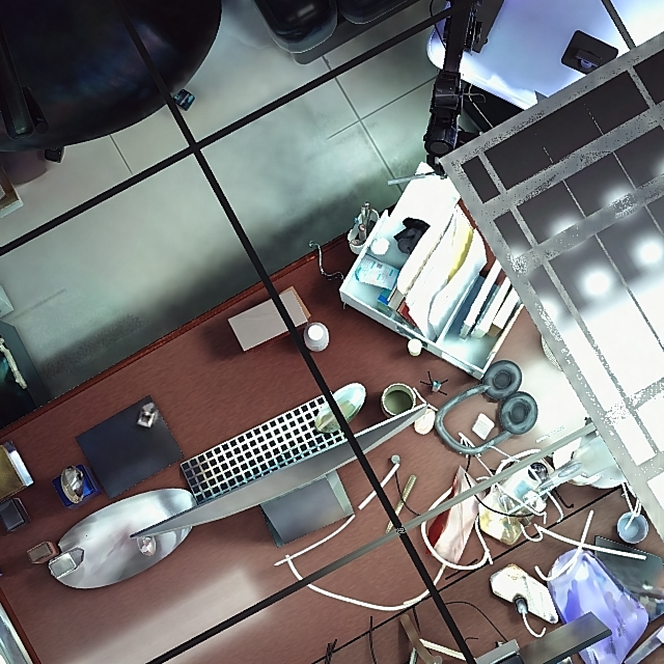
From the camera, how far is the point at column 157, row 203 (meters)? 5.21m.
For the log: distance between the mouse mat located at column 143, row 431 and the dark blue block located at column 82, row 485 (meters)? 0.22m.
How far is the point at column 494, row 315 from me, looking through this camera (meters)? 4.16m.
Is the dark blue block located at column 82, row 485 less than 6m away from where the picture was taken? Yes.
